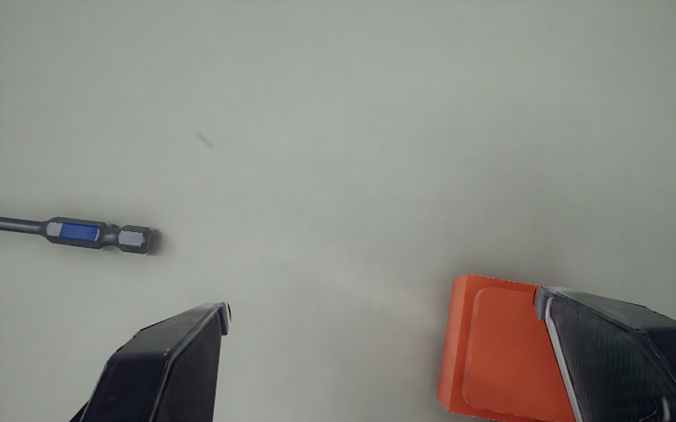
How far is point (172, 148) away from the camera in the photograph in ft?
0.571

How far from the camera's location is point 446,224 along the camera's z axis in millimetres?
170

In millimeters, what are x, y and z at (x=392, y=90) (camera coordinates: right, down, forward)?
(15, -33, 176)

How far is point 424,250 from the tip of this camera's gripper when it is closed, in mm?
64

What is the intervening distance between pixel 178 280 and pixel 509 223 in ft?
0.290

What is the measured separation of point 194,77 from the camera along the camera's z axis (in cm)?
17.7

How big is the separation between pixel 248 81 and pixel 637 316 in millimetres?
123

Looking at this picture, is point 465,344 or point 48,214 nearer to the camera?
point 465,344

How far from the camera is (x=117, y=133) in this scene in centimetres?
17.5

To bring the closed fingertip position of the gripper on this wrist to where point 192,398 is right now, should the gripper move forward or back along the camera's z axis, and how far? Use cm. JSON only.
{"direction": "back", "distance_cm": 2.4}

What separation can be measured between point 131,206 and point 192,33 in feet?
0.167

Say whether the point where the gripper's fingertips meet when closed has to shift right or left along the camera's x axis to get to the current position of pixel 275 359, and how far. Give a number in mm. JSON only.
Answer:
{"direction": "left", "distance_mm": 24}

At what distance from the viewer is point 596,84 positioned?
175 millimetres

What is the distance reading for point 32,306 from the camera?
16.8cm

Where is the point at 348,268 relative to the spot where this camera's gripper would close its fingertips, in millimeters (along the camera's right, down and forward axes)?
(-5, -1, 62)

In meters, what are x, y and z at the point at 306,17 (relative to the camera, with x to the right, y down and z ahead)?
(-0.009, -0.054, 0.179)

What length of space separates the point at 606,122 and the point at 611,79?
1.2 centimetres

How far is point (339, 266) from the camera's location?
168mm

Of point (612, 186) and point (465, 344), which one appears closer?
point (465, 344)

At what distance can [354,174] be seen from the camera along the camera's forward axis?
0.172 meters

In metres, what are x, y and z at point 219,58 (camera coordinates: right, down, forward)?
(-0.033, -0.042, 0.178)

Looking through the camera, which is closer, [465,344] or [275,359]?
[465,344]

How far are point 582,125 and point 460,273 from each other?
0.053m

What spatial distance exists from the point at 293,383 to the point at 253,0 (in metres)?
0.105

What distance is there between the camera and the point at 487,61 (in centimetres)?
17.7
